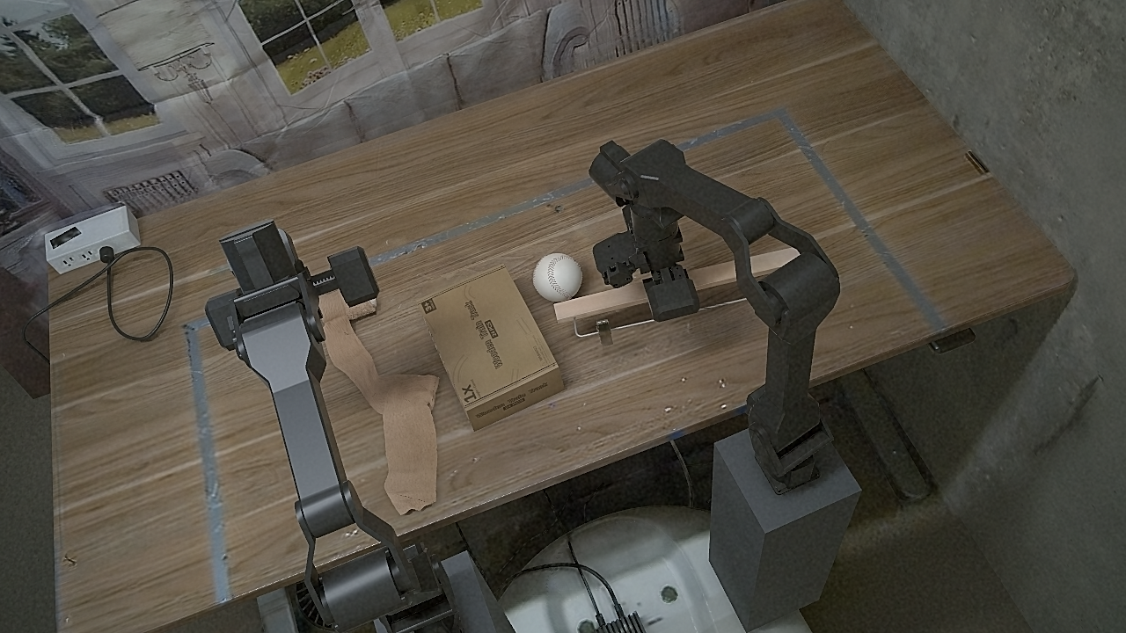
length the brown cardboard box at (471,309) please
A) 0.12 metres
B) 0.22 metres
B
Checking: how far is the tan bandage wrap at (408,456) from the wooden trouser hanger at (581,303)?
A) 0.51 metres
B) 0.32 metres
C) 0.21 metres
B
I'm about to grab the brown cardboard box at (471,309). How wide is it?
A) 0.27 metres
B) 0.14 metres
B
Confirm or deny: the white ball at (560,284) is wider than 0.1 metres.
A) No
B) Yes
A
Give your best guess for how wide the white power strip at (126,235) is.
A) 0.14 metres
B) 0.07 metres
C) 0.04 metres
B
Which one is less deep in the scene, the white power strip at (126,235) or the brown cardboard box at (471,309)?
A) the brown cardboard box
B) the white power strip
A
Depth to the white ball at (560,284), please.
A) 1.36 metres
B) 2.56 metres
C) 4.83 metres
A
